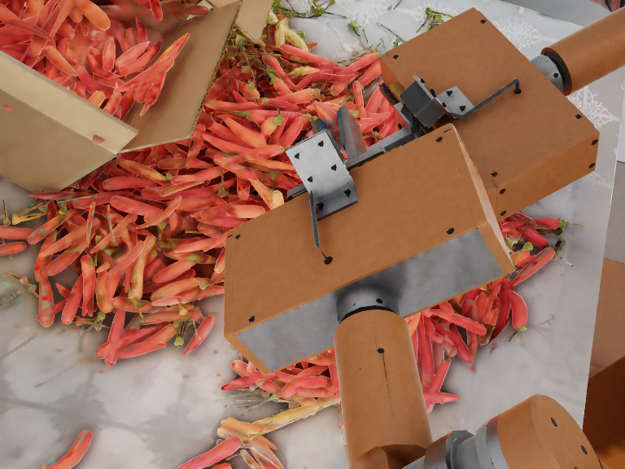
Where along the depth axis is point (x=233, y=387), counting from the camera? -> About 695 mm from the camera.
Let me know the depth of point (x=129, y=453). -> Estimated at 675 mm.
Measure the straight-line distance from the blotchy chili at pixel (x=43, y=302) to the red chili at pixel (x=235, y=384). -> That's roughly 194 mm.
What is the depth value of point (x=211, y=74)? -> Somewhere near 607 mm.
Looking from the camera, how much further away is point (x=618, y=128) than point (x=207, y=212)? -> Around 118 mm deeper.
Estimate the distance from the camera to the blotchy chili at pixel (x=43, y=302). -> Somewhere near 713 mm.
